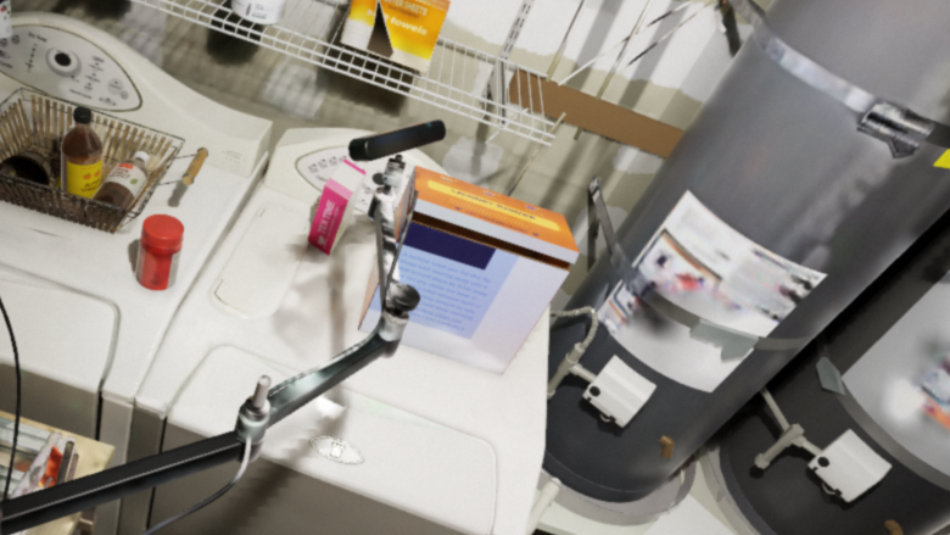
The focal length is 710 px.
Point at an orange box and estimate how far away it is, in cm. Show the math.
Location: (402, 29)
Edge pixels: (349, 5), (438, 37)
Size in the image = √((438 − 349)² + (37 − 5)²) = 95 px
Actual size ≈ 17.9 cm
Distance = focal length × actual size ÷ size in the image = 710 × 17.9 ÷ 95 = 133.8 cm
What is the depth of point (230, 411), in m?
1.157
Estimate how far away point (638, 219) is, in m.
1.520
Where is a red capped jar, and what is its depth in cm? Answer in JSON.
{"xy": [157, 266], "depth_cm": 117.6}
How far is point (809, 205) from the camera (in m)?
1.225
